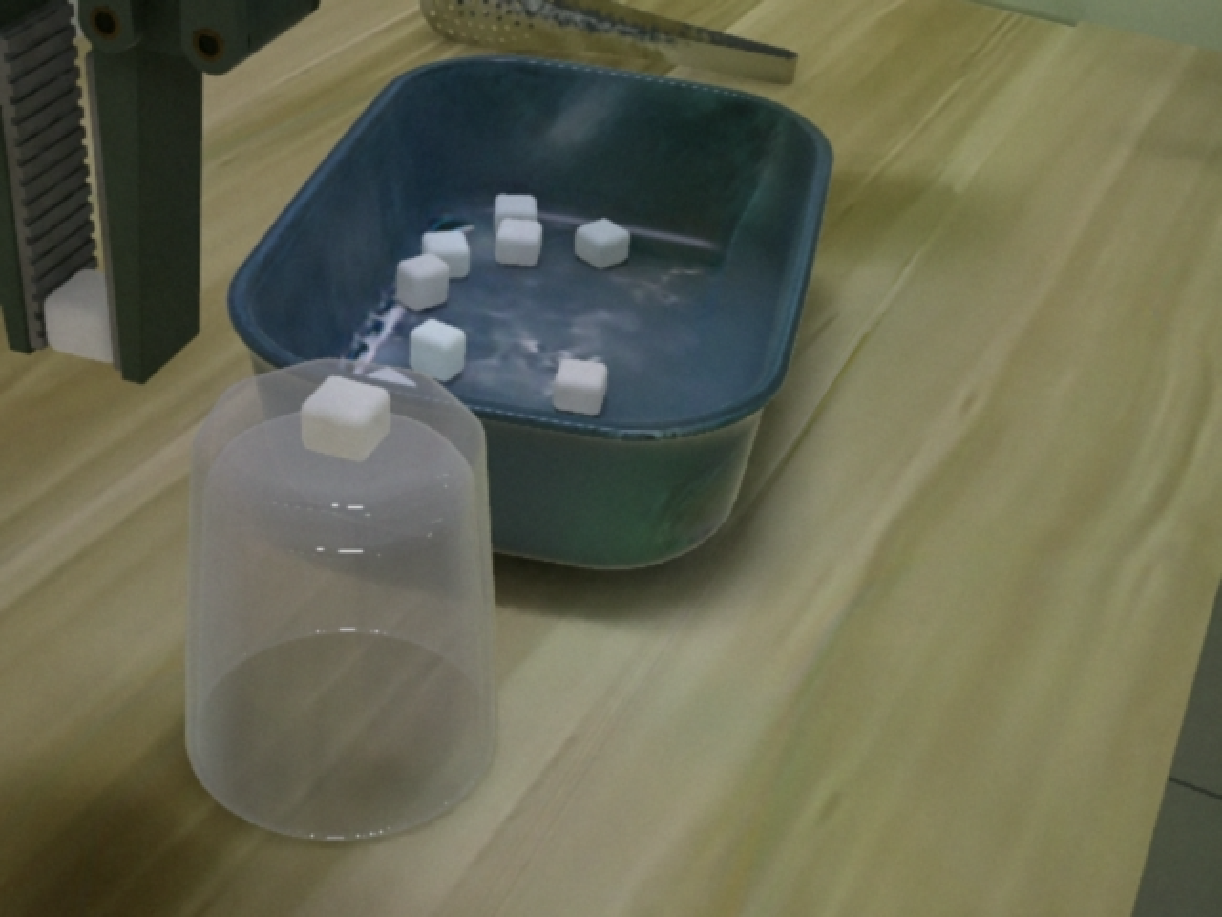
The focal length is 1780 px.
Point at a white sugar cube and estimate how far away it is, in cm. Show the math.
Pixel: (522, 239)
Edge pixels: (496, 239), (542, 244)
Span in pixels = √((542 - 496)² + (244 - 239)²) = 46 px
Physical span ≈ 1.7 cm
Distance = focal length · physical span / span in pixels = 1780 · 1.7 / 46 = 65.8 cm
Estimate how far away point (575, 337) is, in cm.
63.3
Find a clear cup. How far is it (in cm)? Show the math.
Pixel: (294, 671)
Edge pixels: (341, 359), (341, 840)
Span in pixels = 840 - 359 = 481 px
Physical span ≈ 11.6 cm
Distance = focal length · physical span / span in pixels = 1780 · 11.6 / 481 = 42.9 cm
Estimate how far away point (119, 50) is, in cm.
31.0
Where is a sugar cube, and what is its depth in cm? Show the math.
Pixel: (88, 314)
Edge pixels: (73, 275), (80, 356)
Span in pixels = √((80 - 73)² + (356 - 275)²) = 81 px
Physical span ≈ 1.7 cm
Distance = focal length · physical span / span in pixels = 1780 · 1.7 / 81 = 37.4 cm
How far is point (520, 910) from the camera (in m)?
0.420
